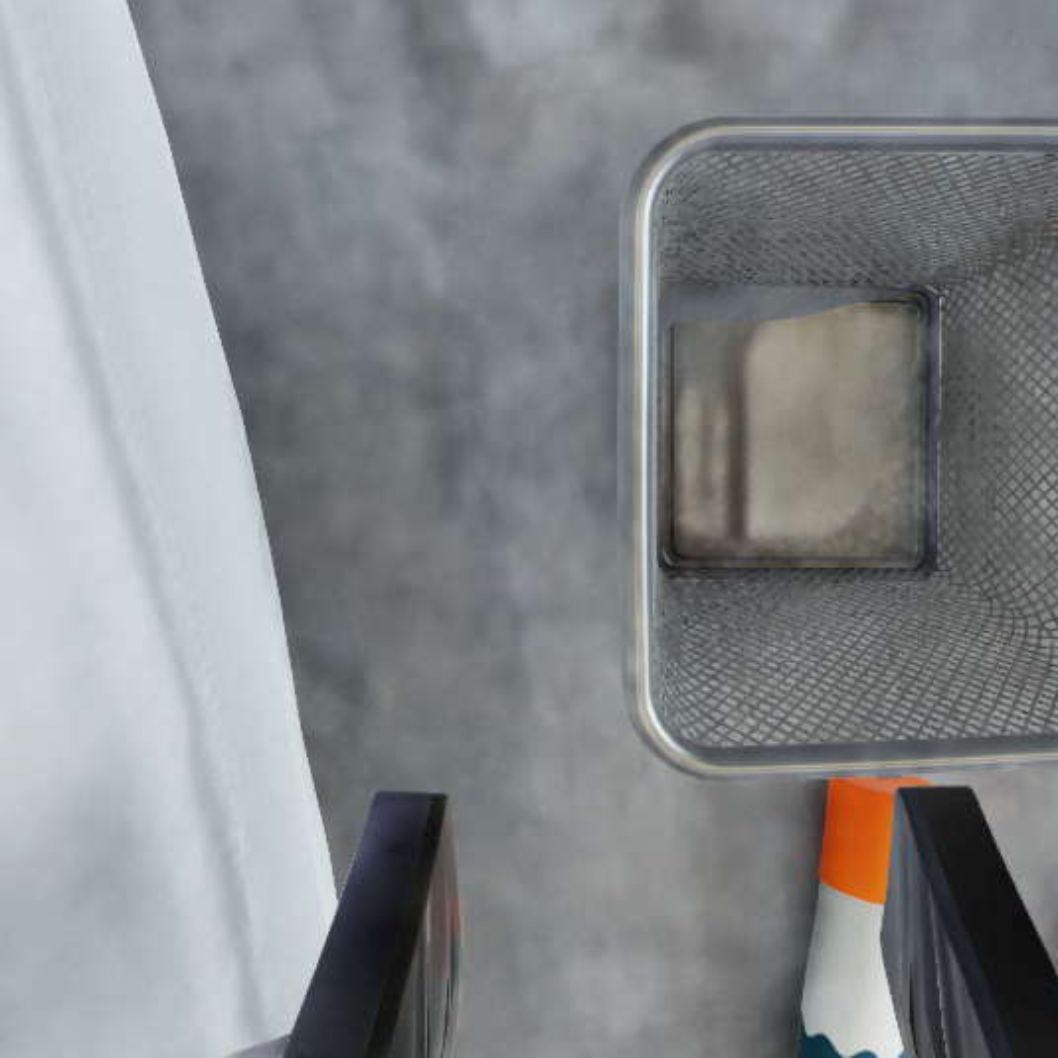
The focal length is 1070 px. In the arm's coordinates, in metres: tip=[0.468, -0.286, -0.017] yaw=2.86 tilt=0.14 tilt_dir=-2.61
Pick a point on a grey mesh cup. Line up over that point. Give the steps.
Grey mesh cup: at (726, 426)
Where the gripper would land: (624, 609)
Offset right in the image: about 0.034 m
Offset up in the image: about -0.003 m
Image right, in the arm's axes = (cos(yaw), sin(yaw)) = (cos(2.86), sin(2.86)) = (-0.961, 0.278)
Image up, in the arm's axes = (-sin(yaw), cos(yaw)) = (-0.278, -0.961)
Move = offset right * image right + offset up * image up = 0.034 * (-0.961, 0.278) + (-0.003) * (-0.278, -0.961) = (-0.032, 0.012) m
Goal = tip + move = (0.468, -0.286) + (-0.032, 0.012) = (0.436, -0.274) m
Length of the move = sqrt((-0.032)^2 + 0.012^2) = 0.034 m
Lined up before moving (within 0.02 m)? 0.034 >= 0.02, so no
